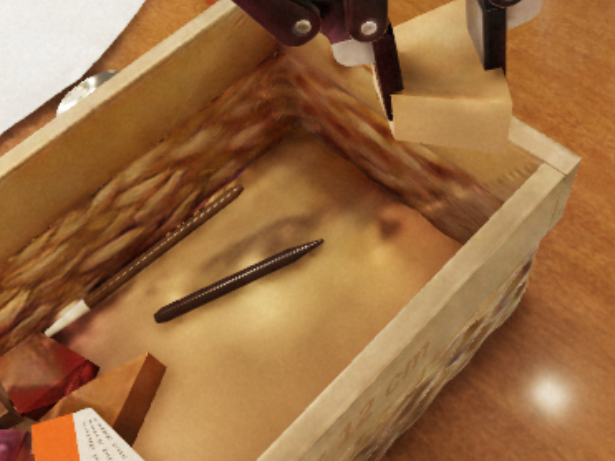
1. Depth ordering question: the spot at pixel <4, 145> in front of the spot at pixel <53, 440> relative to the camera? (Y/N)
N
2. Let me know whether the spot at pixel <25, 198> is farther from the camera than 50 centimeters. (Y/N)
N
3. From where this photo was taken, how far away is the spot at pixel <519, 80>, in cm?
43.3
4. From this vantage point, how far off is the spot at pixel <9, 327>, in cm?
36.4
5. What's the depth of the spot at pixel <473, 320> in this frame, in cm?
29.8
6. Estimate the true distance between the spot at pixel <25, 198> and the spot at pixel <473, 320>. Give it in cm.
21.4
